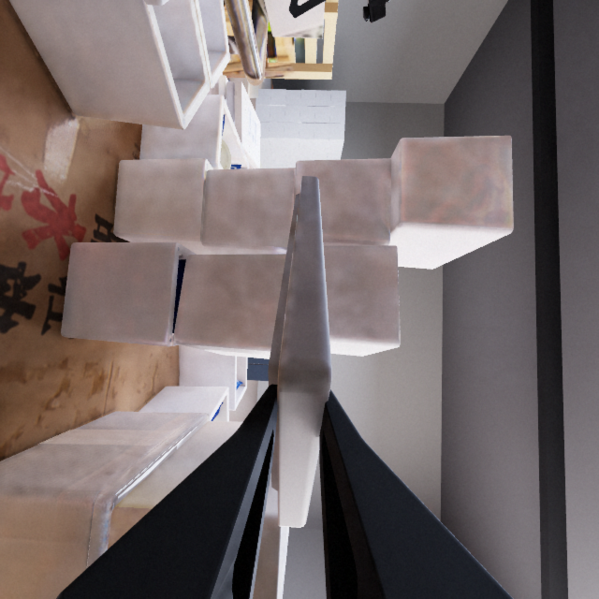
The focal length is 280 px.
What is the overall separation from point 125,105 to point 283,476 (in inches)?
18.64

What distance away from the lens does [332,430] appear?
7.7cm

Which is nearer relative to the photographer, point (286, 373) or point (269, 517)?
point (286, 373)

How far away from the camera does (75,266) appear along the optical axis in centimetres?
39.5

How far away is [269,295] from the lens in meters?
0.399

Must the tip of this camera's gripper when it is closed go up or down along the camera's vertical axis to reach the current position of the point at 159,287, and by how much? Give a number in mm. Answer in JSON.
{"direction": "up", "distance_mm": 54}

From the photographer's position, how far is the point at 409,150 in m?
0.408

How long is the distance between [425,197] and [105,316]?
476 mm

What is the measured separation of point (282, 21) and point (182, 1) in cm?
82.5

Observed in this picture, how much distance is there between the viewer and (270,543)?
24.1 centimetres

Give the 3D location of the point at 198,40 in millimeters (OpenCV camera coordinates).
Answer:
(-148, -380, 414)

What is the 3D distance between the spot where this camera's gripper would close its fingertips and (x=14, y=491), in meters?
0.341

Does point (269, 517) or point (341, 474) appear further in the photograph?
point (269, 517)

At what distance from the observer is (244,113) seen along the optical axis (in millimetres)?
720

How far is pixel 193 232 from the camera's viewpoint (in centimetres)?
47.3

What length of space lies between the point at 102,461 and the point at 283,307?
33.8cm

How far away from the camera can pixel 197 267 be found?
0.417 metres

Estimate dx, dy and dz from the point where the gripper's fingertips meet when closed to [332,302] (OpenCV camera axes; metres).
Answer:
(0.045, -0.034, 0.275)

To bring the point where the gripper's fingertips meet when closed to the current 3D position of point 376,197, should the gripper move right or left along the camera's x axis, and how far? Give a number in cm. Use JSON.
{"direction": "right", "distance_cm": 12.3}

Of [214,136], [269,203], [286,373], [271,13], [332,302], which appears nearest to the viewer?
[286,373]

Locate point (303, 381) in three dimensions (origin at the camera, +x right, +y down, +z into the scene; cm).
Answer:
(0.1, 2.5, 8.7)

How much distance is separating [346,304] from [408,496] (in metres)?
0.333

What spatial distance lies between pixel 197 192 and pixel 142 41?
19.3 cm

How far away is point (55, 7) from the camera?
300 millimetres

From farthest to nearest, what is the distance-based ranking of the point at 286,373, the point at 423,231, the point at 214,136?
the point at 214,136, the point at 423,231, the point at 286,373

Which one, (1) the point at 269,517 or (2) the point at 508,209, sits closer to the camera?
(1) the point at 269,517

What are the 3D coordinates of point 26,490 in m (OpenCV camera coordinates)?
(-0.257, 0.180, 0.265)
